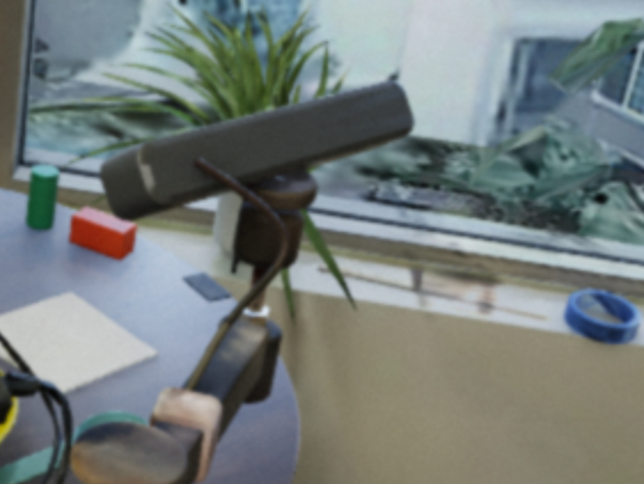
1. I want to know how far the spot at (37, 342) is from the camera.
1.22 meters.
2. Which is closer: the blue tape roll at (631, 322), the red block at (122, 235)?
The red block.
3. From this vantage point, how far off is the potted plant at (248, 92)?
1.72 meters.
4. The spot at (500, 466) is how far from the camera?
1.95 meters.
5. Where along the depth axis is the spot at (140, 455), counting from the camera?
0.52 meters.
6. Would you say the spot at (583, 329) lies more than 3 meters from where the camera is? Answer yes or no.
No.
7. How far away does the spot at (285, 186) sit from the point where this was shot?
0.65 meters.
